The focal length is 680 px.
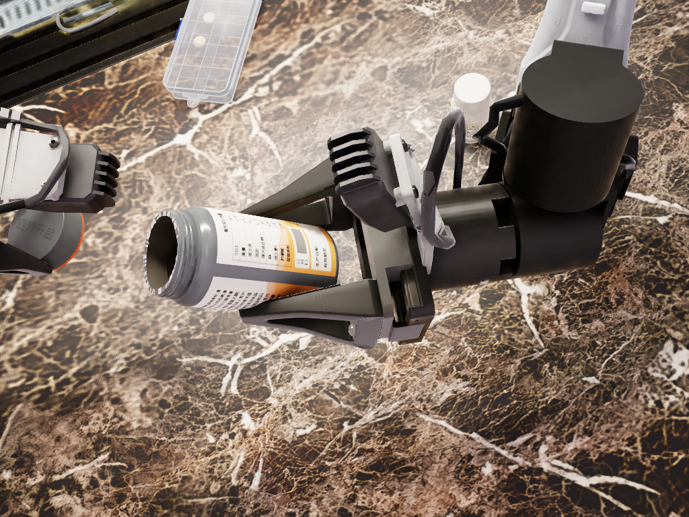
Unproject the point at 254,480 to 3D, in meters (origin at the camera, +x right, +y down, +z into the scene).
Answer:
(-0.068, 0.167, 0.508)

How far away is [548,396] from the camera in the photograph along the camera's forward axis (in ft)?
1.636

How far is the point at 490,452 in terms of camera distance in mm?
491

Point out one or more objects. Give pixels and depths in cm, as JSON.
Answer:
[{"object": "clear pill organizer box", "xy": [213, 56], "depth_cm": 62.6}]

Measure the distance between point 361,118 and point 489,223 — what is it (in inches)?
10.55

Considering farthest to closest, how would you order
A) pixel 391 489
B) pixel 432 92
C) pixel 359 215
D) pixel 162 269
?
pixel 432 92 > pixel 391 489 > pixel 162 269 > pixel 359 215

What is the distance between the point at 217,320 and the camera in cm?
55.8

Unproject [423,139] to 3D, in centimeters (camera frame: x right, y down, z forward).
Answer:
(6.9, -10.3, 58.9)

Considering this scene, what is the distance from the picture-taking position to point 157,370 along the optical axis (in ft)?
1.804

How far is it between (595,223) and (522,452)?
0.644 ft

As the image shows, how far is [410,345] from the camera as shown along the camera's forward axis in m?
0.527

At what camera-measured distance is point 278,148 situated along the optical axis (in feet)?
1.993

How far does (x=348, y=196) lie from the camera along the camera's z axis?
0.289 meters

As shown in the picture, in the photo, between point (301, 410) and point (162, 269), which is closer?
point (162, 269)

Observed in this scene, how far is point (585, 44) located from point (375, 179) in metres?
0.149

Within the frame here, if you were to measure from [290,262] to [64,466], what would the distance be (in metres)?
0.302

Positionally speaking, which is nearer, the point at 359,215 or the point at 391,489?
the point at 359,215

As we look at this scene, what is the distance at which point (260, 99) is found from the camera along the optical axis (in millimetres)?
629
